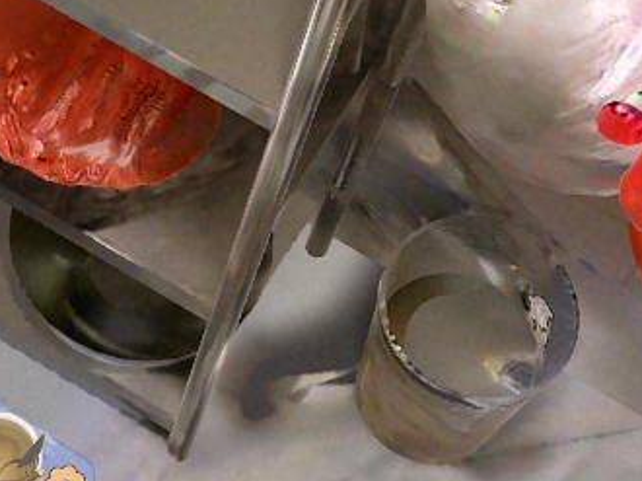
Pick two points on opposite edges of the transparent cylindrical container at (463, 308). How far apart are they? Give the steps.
Actual size ≈ 23.5 cm
Edge pixels: (389, 259), (519, 409)
Size in pixels = √((519 − 389)² + (409 − 259)²) = 198 px
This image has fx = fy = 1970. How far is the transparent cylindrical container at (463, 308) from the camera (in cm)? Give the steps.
Depth = focal length × actual size ÷ size in pixels = 1970 × 23.5 ÷ 198 = 233.8 cm
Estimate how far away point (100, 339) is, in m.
2.361
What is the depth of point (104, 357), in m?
2.406
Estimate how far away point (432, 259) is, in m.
2.468
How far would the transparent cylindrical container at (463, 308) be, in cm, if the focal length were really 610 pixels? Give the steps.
Depth = focal length × actual size ÷ size in pixels = 610 × 23.5 ÷ 198 = 72.4 cm
